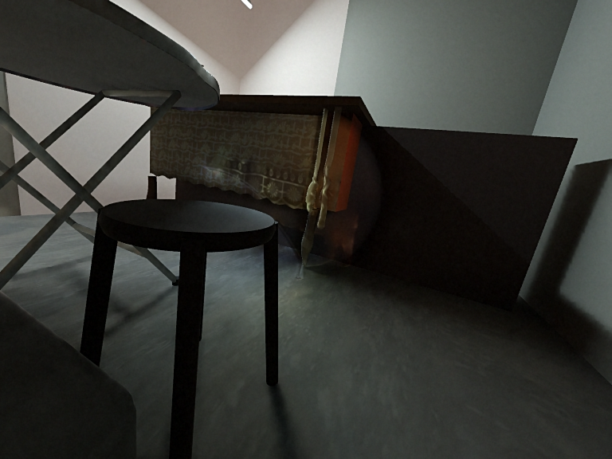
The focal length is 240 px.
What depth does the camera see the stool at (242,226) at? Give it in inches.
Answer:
15.8in
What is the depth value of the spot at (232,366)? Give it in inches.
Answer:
26.0in
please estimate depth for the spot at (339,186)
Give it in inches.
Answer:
52.4in
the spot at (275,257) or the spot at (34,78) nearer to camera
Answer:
the spot at (275,257)
